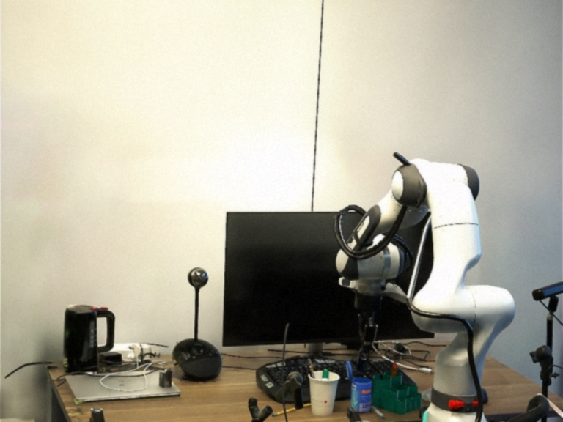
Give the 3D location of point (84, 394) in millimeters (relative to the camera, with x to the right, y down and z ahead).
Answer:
(-560, 523, 3292)

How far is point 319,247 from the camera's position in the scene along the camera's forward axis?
11.861ft

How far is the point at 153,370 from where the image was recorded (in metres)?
3.547

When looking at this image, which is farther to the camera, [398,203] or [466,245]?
[398,203]

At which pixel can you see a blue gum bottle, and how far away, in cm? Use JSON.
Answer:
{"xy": [360, 397], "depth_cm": 328.0}

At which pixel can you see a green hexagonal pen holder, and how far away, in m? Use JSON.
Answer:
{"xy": [395, 400], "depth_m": 3.304}

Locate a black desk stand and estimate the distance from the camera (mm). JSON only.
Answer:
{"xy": [193, 363], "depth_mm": 3482}

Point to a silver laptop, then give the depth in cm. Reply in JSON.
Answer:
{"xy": [91, 385], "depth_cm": 337.9}

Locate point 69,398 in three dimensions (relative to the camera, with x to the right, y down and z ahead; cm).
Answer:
(-60.8, 53.6, 331.0)

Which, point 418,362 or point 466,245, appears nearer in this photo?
point 466,245

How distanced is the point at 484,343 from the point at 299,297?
3.398 feet

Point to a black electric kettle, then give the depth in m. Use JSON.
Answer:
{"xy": [78, 354], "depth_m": 3.506}

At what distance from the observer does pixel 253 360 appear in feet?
12.357

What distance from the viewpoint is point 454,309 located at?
262.8cm

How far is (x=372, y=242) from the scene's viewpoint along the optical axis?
304.0 cm

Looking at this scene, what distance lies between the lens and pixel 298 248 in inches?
141.56

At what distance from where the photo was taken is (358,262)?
3.083 metres

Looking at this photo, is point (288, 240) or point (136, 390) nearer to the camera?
point (136, 390)

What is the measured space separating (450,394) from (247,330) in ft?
3.398

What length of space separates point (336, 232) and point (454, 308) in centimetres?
47.2

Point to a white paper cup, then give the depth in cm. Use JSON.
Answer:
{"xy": [321, 390], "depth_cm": 323.9}

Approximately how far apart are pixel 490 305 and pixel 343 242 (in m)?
0.472

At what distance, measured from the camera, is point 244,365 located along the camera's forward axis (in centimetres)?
369.8
